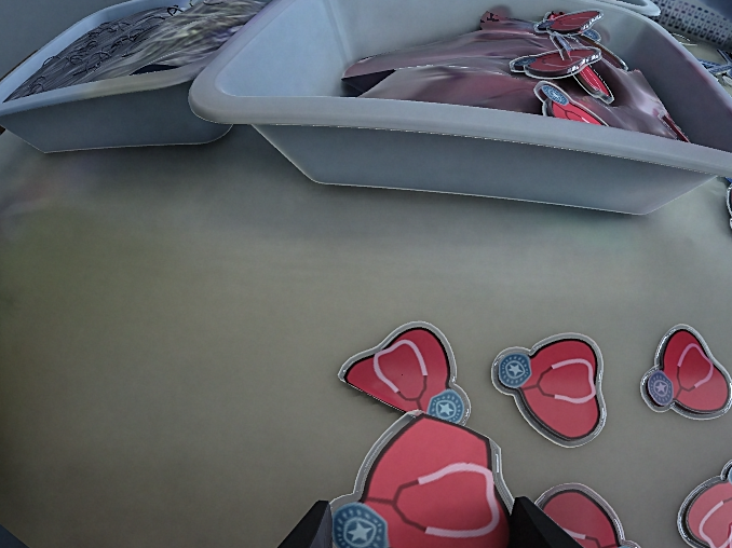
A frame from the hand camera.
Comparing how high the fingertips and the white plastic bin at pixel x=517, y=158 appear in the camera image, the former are lower.
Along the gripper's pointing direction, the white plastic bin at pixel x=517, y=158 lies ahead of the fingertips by 127 mm.
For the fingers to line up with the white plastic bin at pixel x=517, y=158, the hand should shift 52 mm to the right.
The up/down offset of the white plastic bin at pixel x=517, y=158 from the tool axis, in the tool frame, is 90 mm up.
